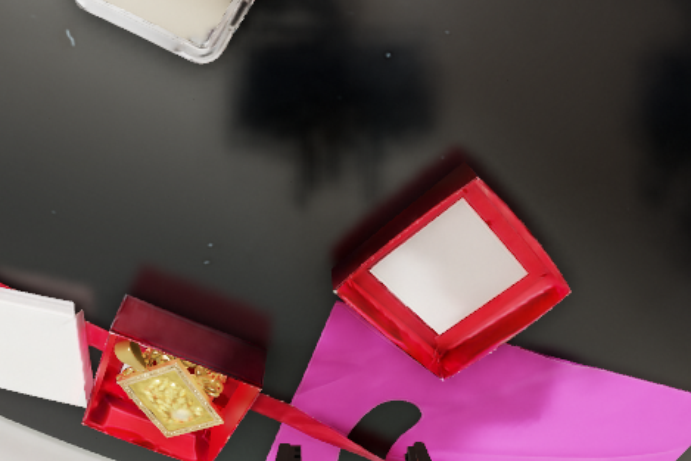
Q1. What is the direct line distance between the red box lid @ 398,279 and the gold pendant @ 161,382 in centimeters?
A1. 12.7 centimetres

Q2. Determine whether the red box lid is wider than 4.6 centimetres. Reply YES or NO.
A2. YES

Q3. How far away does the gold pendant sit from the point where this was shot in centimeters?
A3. 26.6 centimetres

